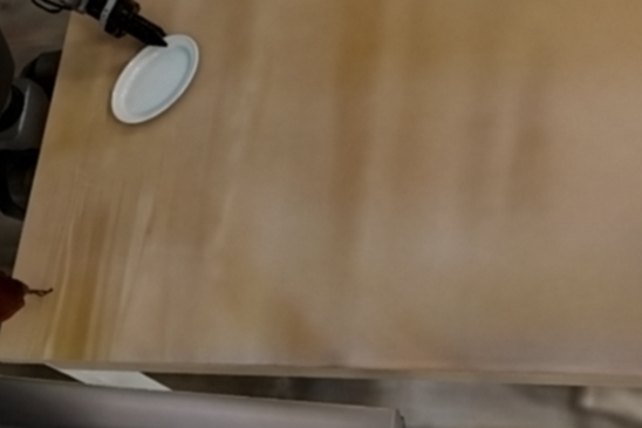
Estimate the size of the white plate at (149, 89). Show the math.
True size: about 17.8 cm
Edges: (116, 117), (193, 40)
Size in the image = sqrt((193 - 116)^2 + (117 - 40)^2) = 109 px
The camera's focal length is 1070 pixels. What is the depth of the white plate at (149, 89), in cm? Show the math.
Distance = focal length * true size / size in the image = 1070 * 17.8 / 109 = 174.7 cm
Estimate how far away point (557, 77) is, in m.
1.522
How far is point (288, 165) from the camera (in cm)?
162.6
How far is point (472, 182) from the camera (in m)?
1.511
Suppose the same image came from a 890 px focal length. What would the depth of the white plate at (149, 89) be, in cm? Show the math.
Distance = focal length * true size / size in the image = 890 * 17.8 / 109 = 145.3 cm
